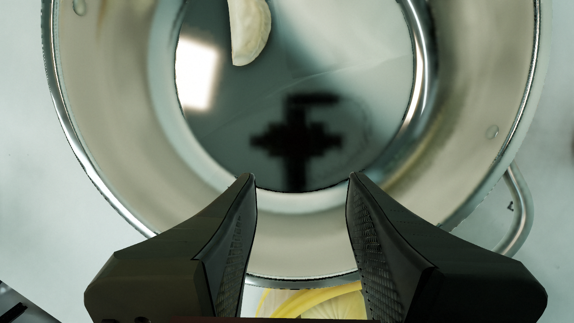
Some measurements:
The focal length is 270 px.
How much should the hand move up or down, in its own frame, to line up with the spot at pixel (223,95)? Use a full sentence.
For the arm to point straight at the spot at pixel (223,95), its up/down shift in gripper coordinates is 0.012 metres up.
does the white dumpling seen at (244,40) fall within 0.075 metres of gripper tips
no
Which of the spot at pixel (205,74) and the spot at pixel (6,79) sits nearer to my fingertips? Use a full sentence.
For the spot at pixel (205,74) versus the spot at pixel (6,79), the item nearer the tool tip is the spot at pixel (205,74).
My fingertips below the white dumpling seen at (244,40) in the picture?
Yes.
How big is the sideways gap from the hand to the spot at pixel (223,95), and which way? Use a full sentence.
The side-to-side move that centers the gripper on the spot at pixel (223,95) is 0.061 metres to the left.
